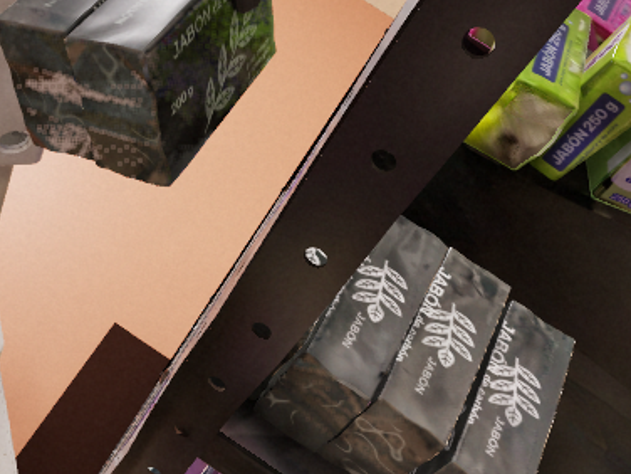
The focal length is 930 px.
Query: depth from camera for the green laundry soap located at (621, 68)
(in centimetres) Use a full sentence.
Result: The green laundry soap located at (621, 68) appears at a camera distance of 55.8 cm.
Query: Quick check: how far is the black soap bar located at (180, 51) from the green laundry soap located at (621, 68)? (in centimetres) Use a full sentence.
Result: The 3D distance between the black soap bar located at (180, 51) and the green laundry soap located at (621, 68) comes to 30.9 cm.
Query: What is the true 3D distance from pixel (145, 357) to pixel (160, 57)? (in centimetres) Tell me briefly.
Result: From pixel (145, 357) to pixel (160, 57) it is 191.6 cm.
